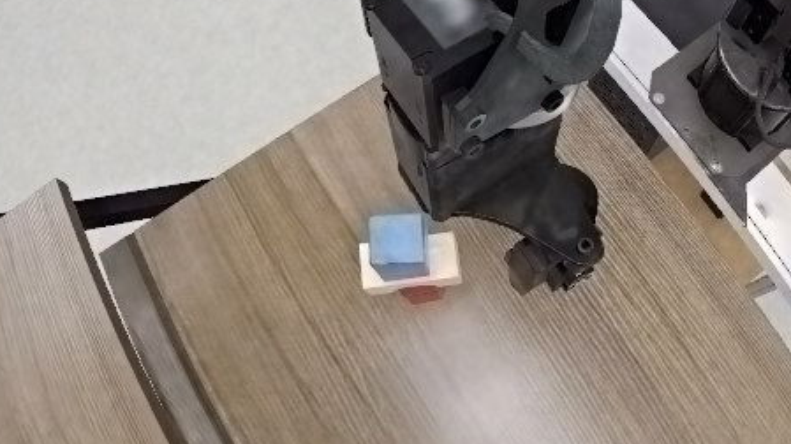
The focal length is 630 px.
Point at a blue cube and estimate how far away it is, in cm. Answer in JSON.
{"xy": [402, 240], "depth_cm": 33.5}
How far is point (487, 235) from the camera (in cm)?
48.2
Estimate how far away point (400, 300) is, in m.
0.475
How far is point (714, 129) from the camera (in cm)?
47.5
